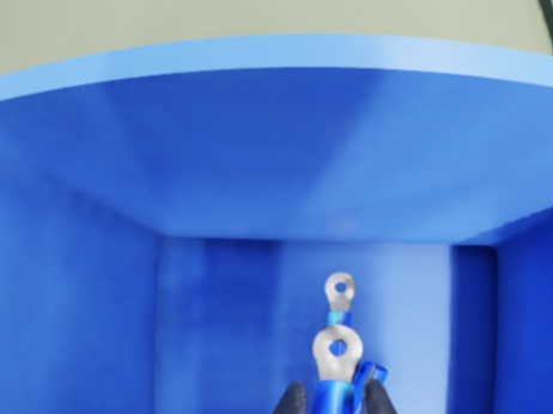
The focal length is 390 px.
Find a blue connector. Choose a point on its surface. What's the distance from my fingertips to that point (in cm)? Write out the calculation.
Where the fingertips would meet: pixel (334, 394), depth ≈ 9.7 cm
Blue connector: pixel (334, 396), depth ≈ 9.1 cm
Ahead = object depth - fingertip depth = 9.1 - 9.7 = -0.6 cm
Right of the fingertips ≈ 0.0 cm
Down from the fingertips ≈ -0.2 cm
Distance = sqrt(ahead^2 + right^2 + down^2) = sqrt((-0.6)^2 + 0.0^2 + (-0.2)^2) = 0.6 cm
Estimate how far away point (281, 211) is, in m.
0.13
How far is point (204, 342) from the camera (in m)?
0.17
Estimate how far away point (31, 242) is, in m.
0.09
